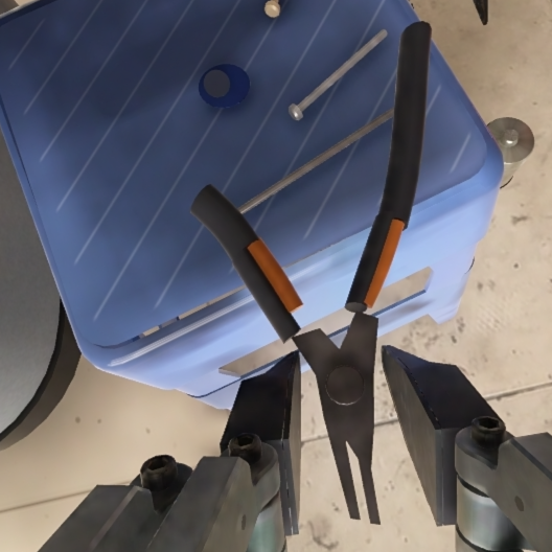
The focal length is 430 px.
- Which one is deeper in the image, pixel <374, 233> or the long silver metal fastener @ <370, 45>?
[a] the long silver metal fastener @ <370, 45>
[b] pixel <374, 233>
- a
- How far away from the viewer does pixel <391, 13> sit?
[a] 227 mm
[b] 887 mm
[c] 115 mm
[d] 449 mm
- a
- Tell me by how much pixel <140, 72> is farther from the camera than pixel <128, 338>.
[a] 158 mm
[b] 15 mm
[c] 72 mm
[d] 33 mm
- d
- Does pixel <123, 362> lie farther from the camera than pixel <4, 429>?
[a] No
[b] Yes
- a
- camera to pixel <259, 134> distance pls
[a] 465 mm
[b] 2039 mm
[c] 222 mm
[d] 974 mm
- c
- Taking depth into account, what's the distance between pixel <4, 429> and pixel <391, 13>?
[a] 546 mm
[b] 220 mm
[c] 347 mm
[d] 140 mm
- a
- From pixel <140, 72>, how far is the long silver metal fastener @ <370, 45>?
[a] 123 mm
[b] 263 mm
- a
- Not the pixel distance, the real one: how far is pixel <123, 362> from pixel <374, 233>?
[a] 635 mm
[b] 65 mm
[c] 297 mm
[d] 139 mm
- d
